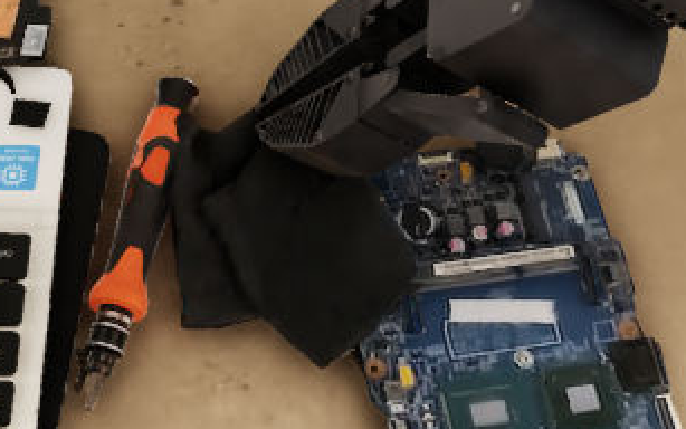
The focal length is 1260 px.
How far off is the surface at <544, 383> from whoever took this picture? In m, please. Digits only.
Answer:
0.439
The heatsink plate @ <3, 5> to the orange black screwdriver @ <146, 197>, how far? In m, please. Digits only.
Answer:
0.108
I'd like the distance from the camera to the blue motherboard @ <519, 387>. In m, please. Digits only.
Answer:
0.437
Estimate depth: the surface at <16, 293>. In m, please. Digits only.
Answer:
0.437
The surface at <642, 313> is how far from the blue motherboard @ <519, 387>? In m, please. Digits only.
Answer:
0.064
